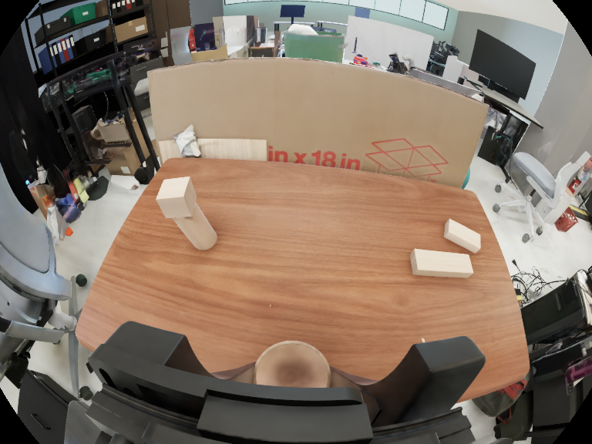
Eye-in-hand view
Going straight from the crumpled silvery wrapping at (184, 146) to the swivel chair at (543, 188) covers 202.8 centimetres.
The depth of the swivel chair at (543, 188) is 96.6 centimetres.
The depth of point (270, 138) is 36.7 centimetres.
The estimated depth of the crumpled silvery wrapping at (184, 146) from the camera is 37.3 centimetres.
Taking depth into account, the wooden cube at (179, 196) and the wooden cylinder block at (201, 236) are 6.4 centimetres apart.
From the rectangular wooden block at (452, 269) to point (256, 80) it is 37.9 centimetres.
In camera coordinates, the rectangular wooden block at (452, 269) has a depth of 23.8 centimetres.
